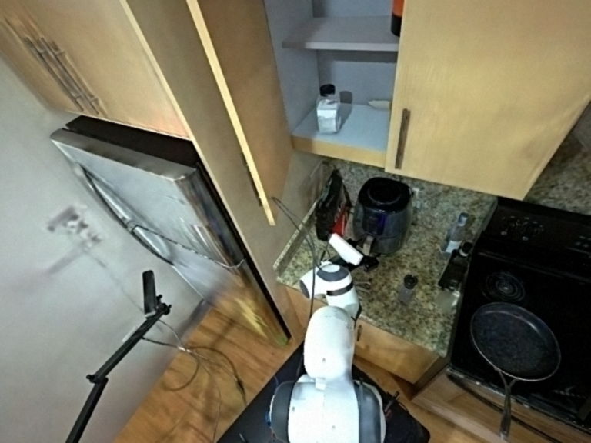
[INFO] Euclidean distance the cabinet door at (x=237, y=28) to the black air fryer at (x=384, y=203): 0.882 metres
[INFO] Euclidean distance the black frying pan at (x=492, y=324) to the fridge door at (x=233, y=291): 1.158 metres
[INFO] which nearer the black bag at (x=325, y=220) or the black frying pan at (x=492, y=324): The black frying pan
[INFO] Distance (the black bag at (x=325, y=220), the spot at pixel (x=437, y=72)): 0.881 metres
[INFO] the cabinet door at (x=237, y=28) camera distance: 0.601 metres
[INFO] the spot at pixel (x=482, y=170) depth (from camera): 0.801 metres
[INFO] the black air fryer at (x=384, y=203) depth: 1.222 metres
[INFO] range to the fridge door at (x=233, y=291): 1.432 metres
